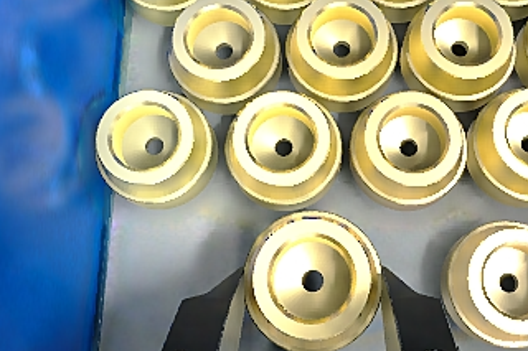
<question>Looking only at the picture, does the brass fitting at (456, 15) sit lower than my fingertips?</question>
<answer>no</answer>
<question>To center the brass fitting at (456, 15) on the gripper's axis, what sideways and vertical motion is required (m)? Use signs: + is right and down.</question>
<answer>(0.051, -0.072)</answer>
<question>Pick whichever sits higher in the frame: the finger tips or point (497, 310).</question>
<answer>the finger tips</answer>
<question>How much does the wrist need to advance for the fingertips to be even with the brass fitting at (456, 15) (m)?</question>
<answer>0.060</answer>
